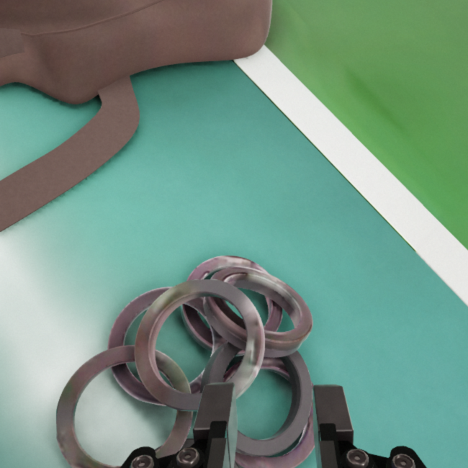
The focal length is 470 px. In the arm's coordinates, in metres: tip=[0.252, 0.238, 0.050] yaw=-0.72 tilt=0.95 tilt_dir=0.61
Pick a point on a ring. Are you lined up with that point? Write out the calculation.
Ring: pixel (148, 339)
Where the gripper would land if it went straight down: (206, 448)
Offset right in the image ≈ -0.034 m
Offset up in the image ≈ 0.039 m
Image right, in the arm's axes = (cos(yaw), sin(yaw)) = (cos(-0.72), sin(-0.72)) = (0.752, -0.659)
Image up, in the arm's axes = (-sin(yaw), cos(yaw)) = (0.659, 0.752)
Move = offset right * image right + offset up * image up = -0.034 * (0.752, -0.659) + 0.039 * (0.659, 0.752) = (0.000, 0.052) m
New position = tip + move = (0.252, 0.238) + (0.000, 0.052) = (0.252, 0.290) m
Distance to move = sqrt(0.000^2 + 0.052^2) = 0.052 m
Lined up (within 0.02 m)? 0.052 >= 0.02, so no
